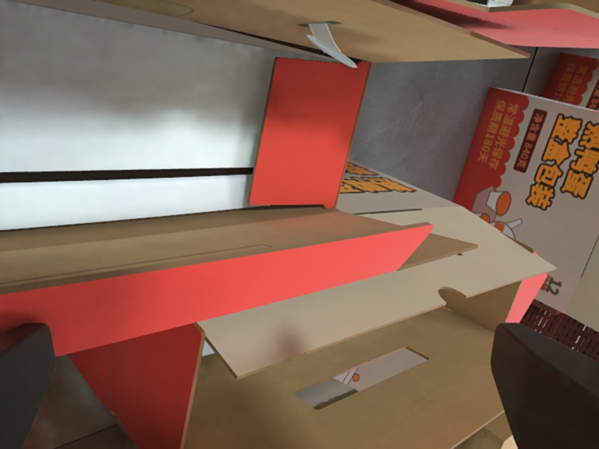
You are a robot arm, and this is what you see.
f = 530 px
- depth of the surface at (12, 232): 196 mm
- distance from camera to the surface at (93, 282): 102 mm
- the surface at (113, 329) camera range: 119 mm
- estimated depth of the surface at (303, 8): 162 mm
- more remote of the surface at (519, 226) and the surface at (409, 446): the surface at (519, 226)
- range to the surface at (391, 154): 703 mm
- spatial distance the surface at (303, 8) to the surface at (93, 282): 106 mm
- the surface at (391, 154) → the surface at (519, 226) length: 246 mm
